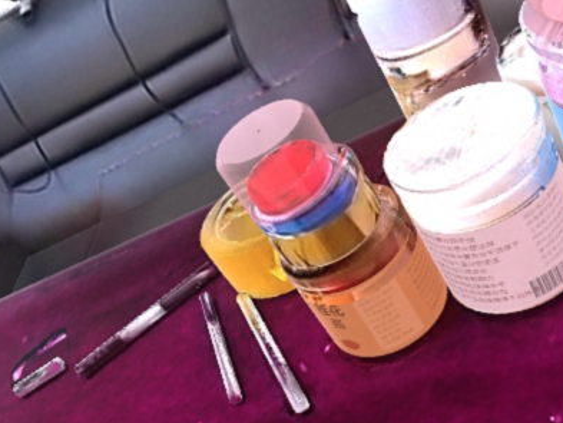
Prompt: How far from the white jar at (513, 238) is the red topped container at (290, 151)? In centimeters, please. Format: JSON
Response: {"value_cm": 13.0}

Prompt: Which is the more faraway one, pixel (264, 263) or pixel (474, 172)? Format: JSON
Response: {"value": "pixel (264, 263)"}

Prompt: Pixel (446, 25) is it farther from camera than the red topped container at (290, 151)? Format: JSON
Response: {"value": true}

Prompt: Which is the more faraway one, pixel (361, 15) or the white jar at (513, 238)? Format: JSON
Response: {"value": "pixel (361, 15)"}

